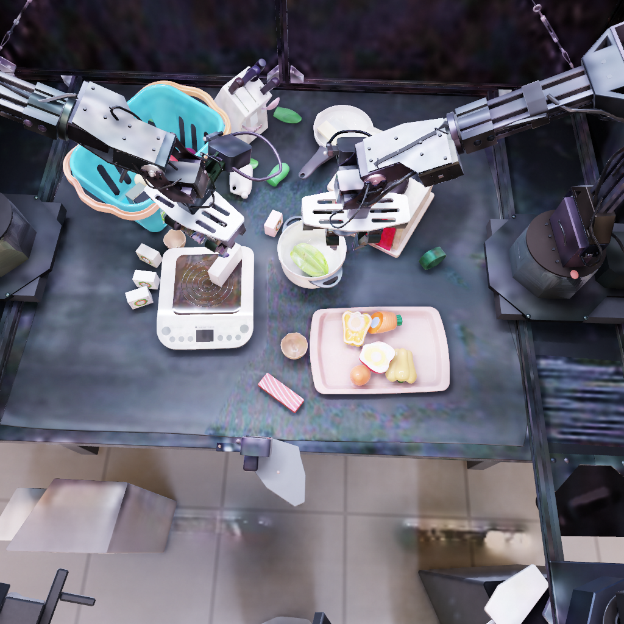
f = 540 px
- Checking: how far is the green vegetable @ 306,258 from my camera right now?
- 91.2 cm.
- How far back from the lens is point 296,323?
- 90.6 cm.
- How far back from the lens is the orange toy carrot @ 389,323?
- 87.1 cm.
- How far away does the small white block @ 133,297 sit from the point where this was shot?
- 89.1 cm.
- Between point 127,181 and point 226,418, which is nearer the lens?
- Point 226,418.
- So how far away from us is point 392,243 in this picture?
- 94.9 cm.
